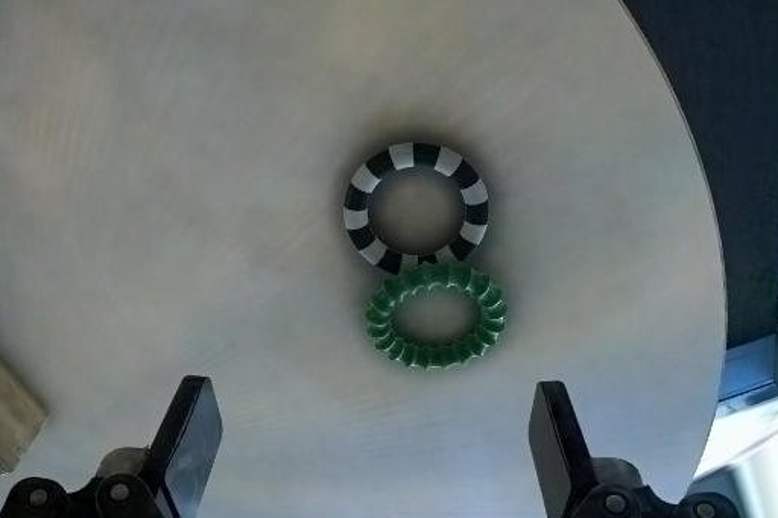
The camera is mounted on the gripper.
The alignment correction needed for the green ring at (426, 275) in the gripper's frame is 19 mm right and 12 mm down.
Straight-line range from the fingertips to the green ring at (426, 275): 82 mm.
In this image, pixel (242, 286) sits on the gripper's left.
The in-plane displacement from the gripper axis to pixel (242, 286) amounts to 67 mm left and 32 mm down.
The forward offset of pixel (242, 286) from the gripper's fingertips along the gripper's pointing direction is 101 mm.
